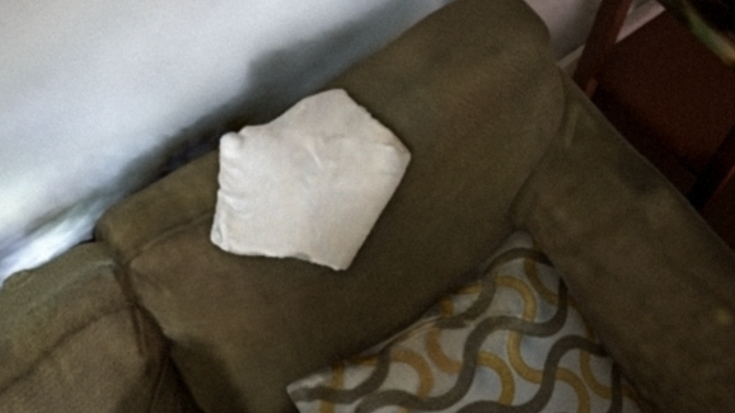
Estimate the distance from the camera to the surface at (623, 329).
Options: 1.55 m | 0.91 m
1.55 m

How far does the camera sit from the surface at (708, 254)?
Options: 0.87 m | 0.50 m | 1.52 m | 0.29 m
1.52 m

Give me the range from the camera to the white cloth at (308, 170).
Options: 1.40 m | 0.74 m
1.40 m

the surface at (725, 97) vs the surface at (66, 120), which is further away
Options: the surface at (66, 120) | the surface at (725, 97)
the surface at (725, 97)

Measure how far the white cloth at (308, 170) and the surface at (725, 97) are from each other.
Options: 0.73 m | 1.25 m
1.25 m

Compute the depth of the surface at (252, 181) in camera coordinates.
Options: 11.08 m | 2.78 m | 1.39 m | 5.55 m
1.39 m

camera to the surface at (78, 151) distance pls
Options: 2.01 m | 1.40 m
1.40 m

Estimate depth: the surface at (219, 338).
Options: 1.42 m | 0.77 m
1.42 m

